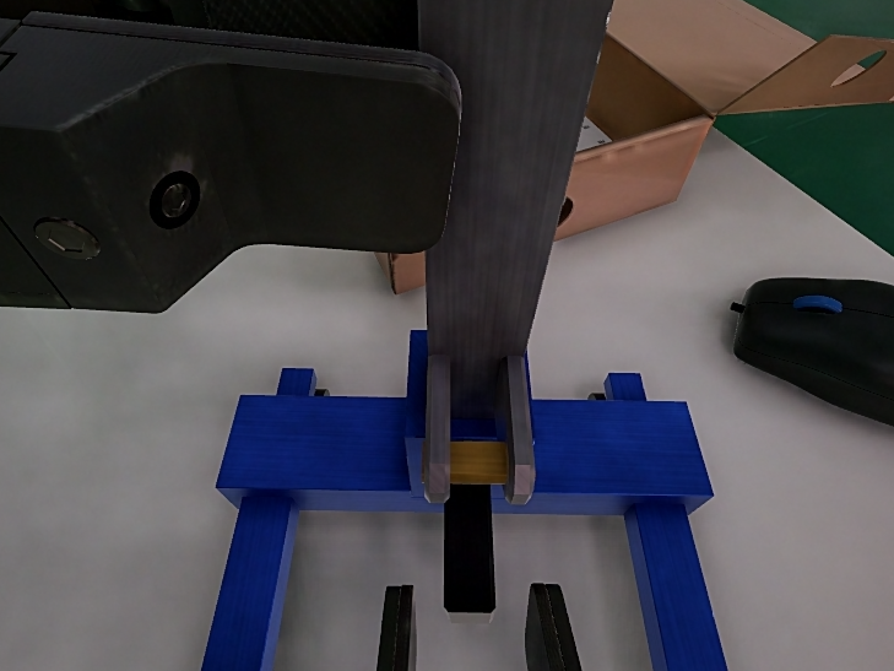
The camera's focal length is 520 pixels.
The black computer mouse appears at a camera distance of 20 centimeters.
For the fingertips to be even with pixel x=157, y=617, the arm must advance 5 centimeters.
For alignment with the black computer mouse, the direction of travel is right.
The horizontal offset in the image from the tool tip to pixel x=346, y=11 is 2 centimeters left.
From the hand camera's perspective, pixel x=346, y=11 is offset from the gripper centerline by 11 centimeters up.
The lateral and vertical move bringing the gripper in line with pixel x=157, y=617 is 10 centimeters left and 7 centimeters down.
